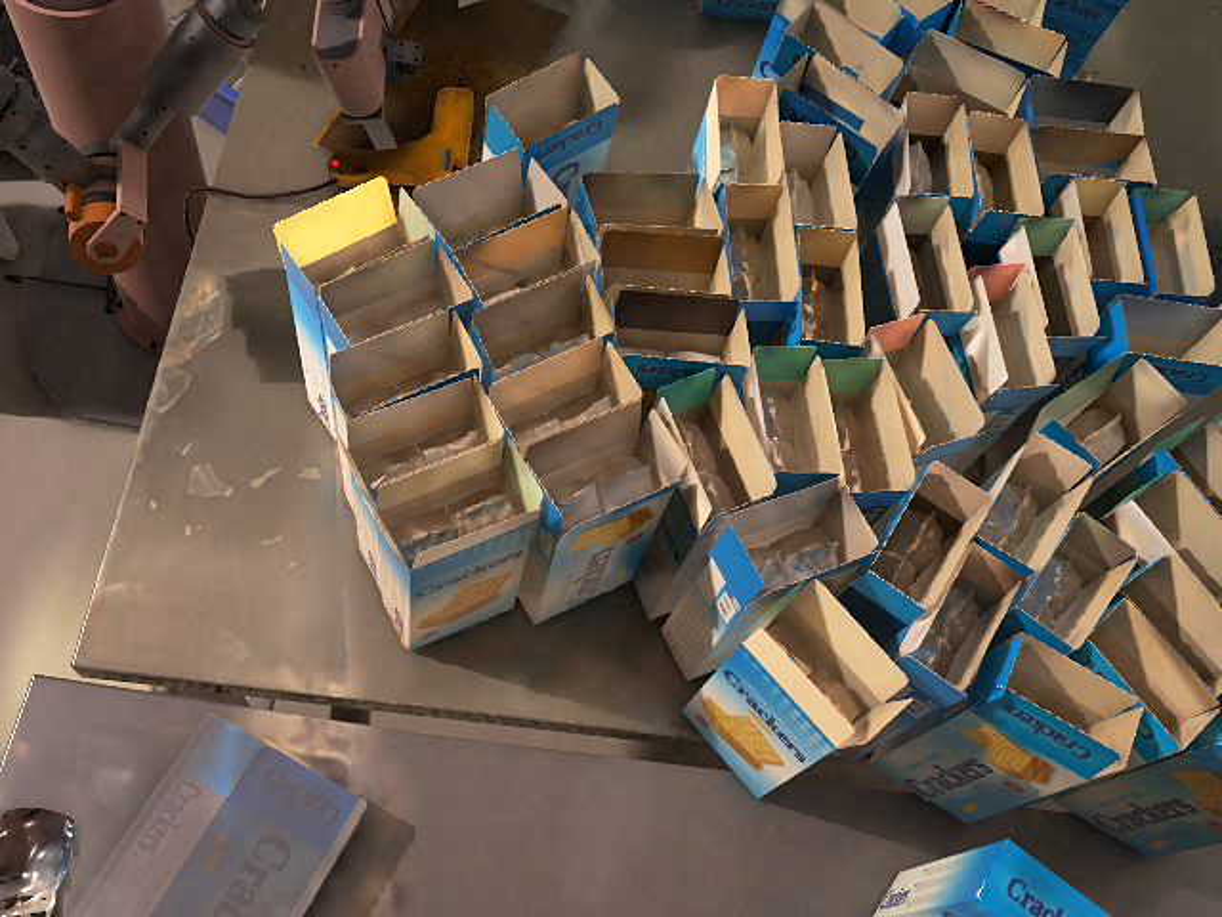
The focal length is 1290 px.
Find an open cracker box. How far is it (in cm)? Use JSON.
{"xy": [810, 149], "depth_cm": 122.2}
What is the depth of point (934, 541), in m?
1.117
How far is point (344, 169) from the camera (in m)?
1.419
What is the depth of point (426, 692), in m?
1.230
